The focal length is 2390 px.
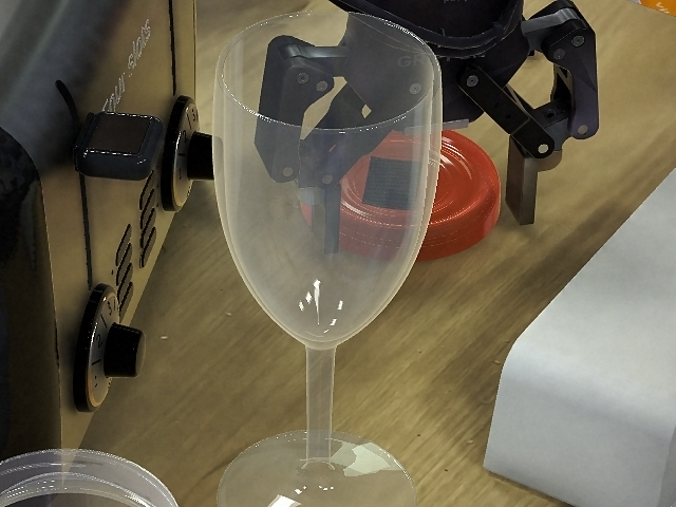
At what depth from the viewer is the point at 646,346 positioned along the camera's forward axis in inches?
37.19

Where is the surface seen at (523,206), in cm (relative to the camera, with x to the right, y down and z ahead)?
(8.4, -2.1, 108.4)

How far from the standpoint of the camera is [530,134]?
1.06 m

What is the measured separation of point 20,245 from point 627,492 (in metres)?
0.26

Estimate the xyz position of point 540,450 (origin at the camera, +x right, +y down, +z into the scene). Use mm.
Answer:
(81, 78, 950)

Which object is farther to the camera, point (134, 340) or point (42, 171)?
point (134, 340)

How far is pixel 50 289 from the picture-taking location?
876 mm

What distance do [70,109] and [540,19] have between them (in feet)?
0.83

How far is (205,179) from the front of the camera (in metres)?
1.05

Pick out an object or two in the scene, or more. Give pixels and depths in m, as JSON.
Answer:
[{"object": "clear wine glass", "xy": [298, 153], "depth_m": 0.804}]

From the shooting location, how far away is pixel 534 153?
3.494ft

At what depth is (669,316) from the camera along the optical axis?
961mm

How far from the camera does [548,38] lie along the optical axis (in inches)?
40.85

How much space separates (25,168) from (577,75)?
30.1cm

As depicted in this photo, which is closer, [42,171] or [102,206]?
[42,171]

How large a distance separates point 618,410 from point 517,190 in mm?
187

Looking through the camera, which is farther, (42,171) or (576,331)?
(576,331)

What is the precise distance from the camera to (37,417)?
0.90m
